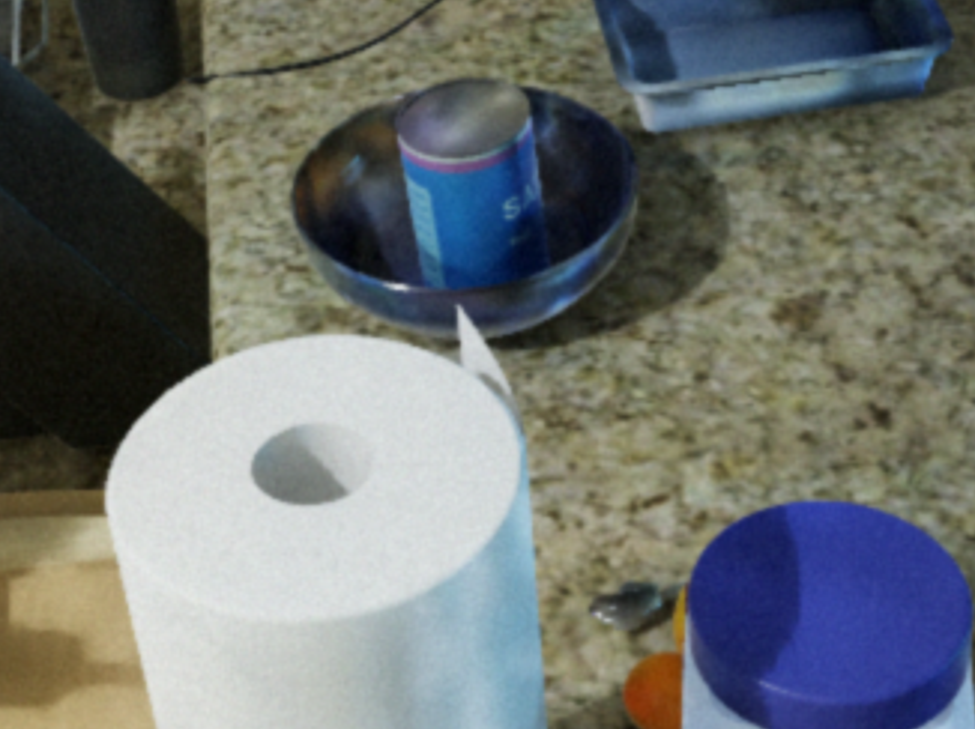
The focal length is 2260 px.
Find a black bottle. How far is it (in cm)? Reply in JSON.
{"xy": [139, 37], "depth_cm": 163.2}
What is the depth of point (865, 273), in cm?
121.9
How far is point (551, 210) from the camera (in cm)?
128.9
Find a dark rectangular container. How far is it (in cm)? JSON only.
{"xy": [791, 10], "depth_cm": 142.1}
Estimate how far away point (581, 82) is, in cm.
140.2
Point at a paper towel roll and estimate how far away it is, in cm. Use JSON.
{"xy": [264, 596], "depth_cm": 71.7}
